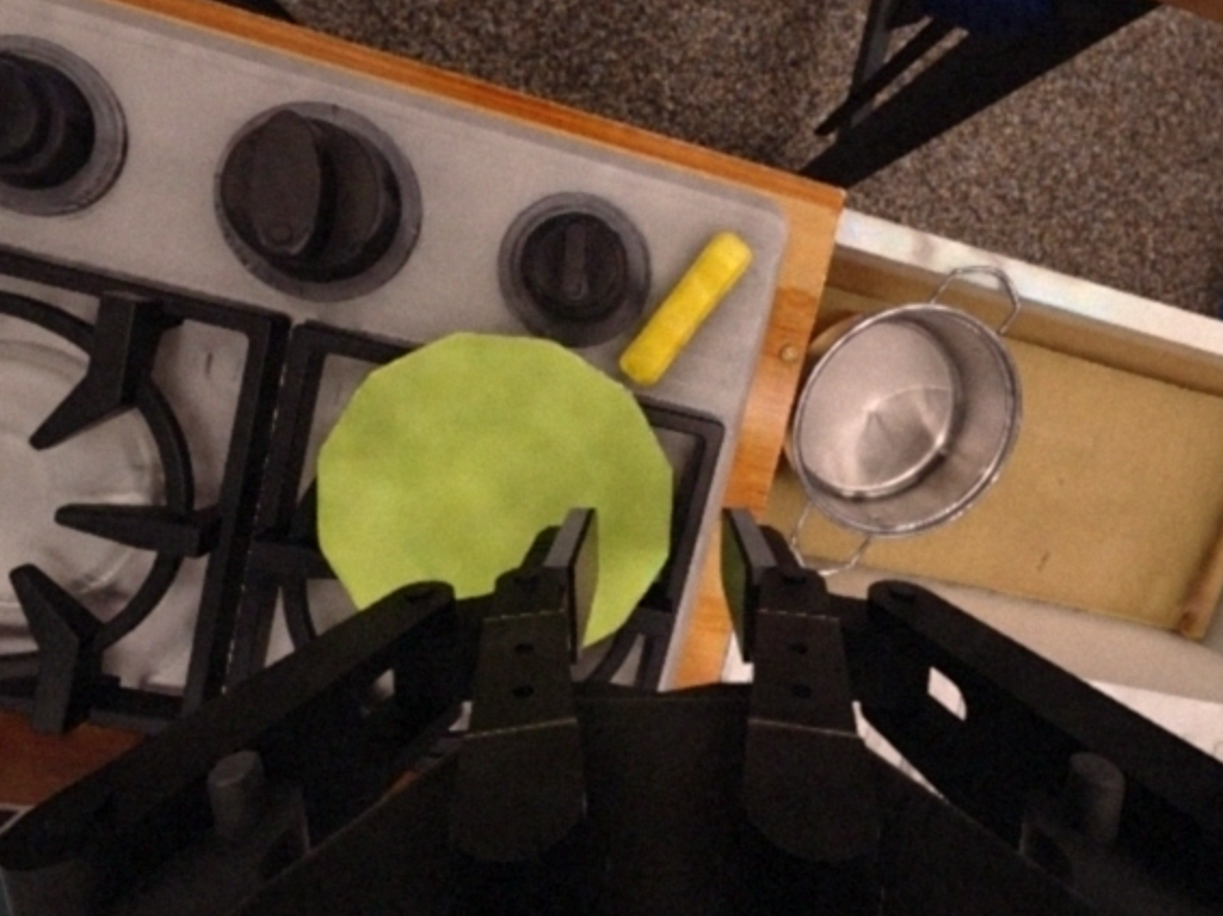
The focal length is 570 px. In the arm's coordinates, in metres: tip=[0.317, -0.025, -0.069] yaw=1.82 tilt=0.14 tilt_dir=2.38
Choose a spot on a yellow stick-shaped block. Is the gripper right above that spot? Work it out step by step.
Yellow stick-shaped block: pixel (640, 368)
Spot straight below the gripper: (650, 524)
Offset right in the image ≈ -0.001 m
Offset up in the image ≈ 0.046 m
Image right, in the arm's axes = (cos(yaw), sin(yaw)) = (cos(1.82), sin(1.82)) = (-0.247, 0.969)
Image up, in the arm's axes = (-sin(yaw), cos(yaw)) = (-0.969, -0.247)
Move = offset right · image right + offset up · image up = -0.001 · (-0.247, 0.969) + 0.046 · (-0.969, -0.247) = (-0.044, -0.012) m
New position = tip + move = (0.317, -0.025) + (-0.044, -0.012) = (0.273, -0.037) m
Length of the move = √((-0.044)² + (-0.012)²) = 0.046 m
Lined up (within 0.02 m)? 0.046 ≥ 0.02, so no
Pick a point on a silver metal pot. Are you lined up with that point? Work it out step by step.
Silver metal pot: pixel (882, 443)
Spot straight below the gripper: (650, 524)
Offset right in the image ≈ 0.116 m
Offset up in the image ≈ 0.007 m
Image right, in the arm's axes = (cos(yaw), sin(yaw)) = (cos(1.82), sin(1.82)) = (-0.247, 0.969)
Image up, in the arm's axes = (-sin(yaw), cos(yaw)) = (-0.969, -0.247)
Move = offset right · image right + offset up · image up = 0.116 · (-0.247, 0.969) + 0.007 · (-0.969, -0.247) = (-0.035, 0.111) m
New position = tip + move = (0.317, -0.025) + (-0.035, 0.111) = (0.282, 0.086) m
Length of the move = √((-0.035)² + 0.111²) = 0.116 m
Lined up (within 0.02 m)? 0.116 ≥ 0.02, so no
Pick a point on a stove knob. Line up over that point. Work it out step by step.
Stove knob: pixel (336, 180)
Spot straight below the gripper: (650, 524)
Offset right in the image ≈ -0.088 m
Offset up in the image ≈ 0.101 m
Image right, in the arm's axes = (cos(yaw), sin(yaw)) = (cos(1.82), sin(1.82)) = (-0.247, 0.969)
Image up, in the arm's axes = (-sin(yaw), cos(yaw)) = (-0.969, -0.247)
Move = offset right · image right + offset up · image up = -0.088 · (-0.247, 0.969) + 0.101 · (-0.969, -0.247) = (-0.076, -0.110) m
New position = tip + move = (0.317, -0.025) + (-0.076, -0.110) = (0.241, -0.135) m
Length of the move = √((-0.076)² + (-0.110)²) = 0.134 m
Lined up before moving (within 0.02 m)? 0.134 ≥ 0.02, so no
